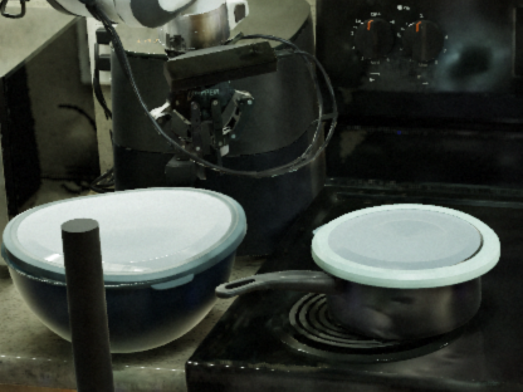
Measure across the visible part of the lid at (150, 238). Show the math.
True size: about 29.4 cm
Endpoints: (2, 238), (242, 238)
Size in pixels = 242 - 2 = 240 px
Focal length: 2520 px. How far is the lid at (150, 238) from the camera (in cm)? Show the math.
Depth = focal length * true size / size in pixels = 2520 * 29.4 / 240 = 308.7 cm
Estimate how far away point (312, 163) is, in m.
3.365
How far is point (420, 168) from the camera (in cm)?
335.7
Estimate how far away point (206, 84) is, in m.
2.976
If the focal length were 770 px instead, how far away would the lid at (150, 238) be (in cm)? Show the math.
Depth = focal length * true size / size in pixels = 770 * 29.4 / 240 = 94.3 cm
